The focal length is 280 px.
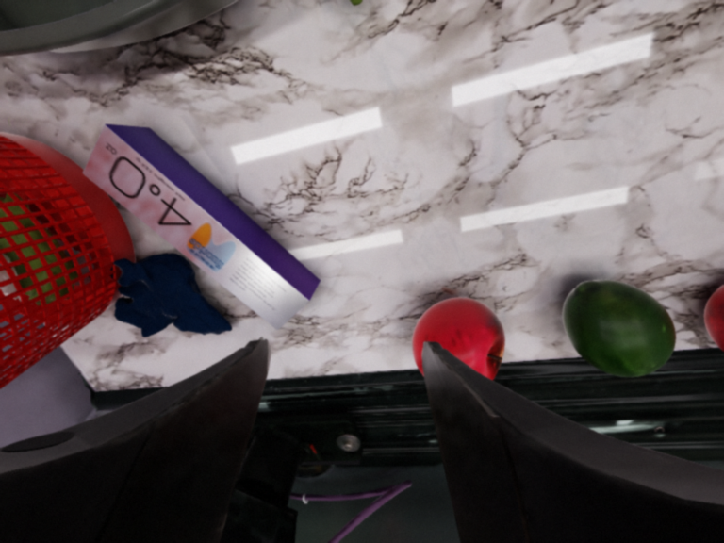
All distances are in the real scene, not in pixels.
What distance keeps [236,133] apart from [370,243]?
141mm

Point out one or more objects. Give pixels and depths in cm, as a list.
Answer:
- long box [147, 167]: 20.2 cm
- green oval fruit [639, 338]: 19.3 cm
- dark blue irregular scrap [174, 297]: 27.3 cm
- red basket [52, 191]: 25.8 cm

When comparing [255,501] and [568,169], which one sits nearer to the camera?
[568,169]

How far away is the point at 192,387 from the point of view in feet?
0.253

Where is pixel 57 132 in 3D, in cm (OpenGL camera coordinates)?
(-26.1, 11.9, -23.9)

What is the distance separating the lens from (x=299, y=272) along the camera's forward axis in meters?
0.251

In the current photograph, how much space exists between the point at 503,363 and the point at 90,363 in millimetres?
497

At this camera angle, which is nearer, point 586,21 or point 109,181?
point 586,21

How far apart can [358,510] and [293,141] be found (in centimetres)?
51.3

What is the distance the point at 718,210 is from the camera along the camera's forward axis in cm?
21.1

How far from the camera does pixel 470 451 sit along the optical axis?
0.249ft

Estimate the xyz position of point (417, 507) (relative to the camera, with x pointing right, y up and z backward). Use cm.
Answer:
(8.0, -34.4, -40.8)

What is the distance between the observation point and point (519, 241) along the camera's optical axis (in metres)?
0.236

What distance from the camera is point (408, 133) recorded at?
211mm

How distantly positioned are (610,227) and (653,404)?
0.207 metres

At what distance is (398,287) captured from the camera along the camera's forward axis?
265mm

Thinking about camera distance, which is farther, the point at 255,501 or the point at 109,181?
the point at 255,501

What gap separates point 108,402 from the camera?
38.3 cm
